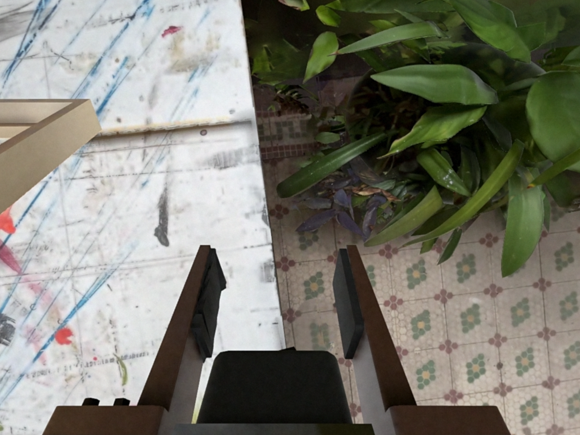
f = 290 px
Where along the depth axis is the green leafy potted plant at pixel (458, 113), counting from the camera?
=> 0.401 m
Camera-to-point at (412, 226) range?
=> 0.521 m
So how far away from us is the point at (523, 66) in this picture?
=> 0.556 m
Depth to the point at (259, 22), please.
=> 0.736 m
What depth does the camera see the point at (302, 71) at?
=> 1.046 m
